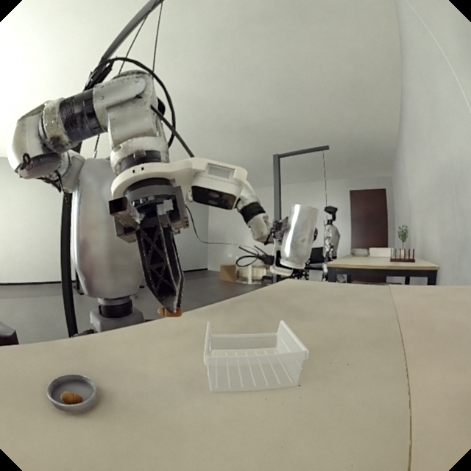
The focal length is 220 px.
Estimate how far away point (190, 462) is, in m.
0.085
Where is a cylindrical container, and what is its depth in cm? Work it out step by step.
Location: (300, 245)
Edge pixels: (291, 267), (306, 205)
Apparent span = √((306 - 291)² + (267 - 205)²) = 64 px
Physical span ≈ 10.7 cm
Depth = focal length × physical span / apparent span = 220 × 10.7 / 64 = 36.8 cm
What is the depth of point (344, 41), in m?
0.992
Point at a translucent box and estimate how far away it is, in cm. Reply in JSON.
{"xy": [227, 367], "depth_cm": 17.1}
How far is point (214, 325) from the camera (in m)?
0.354
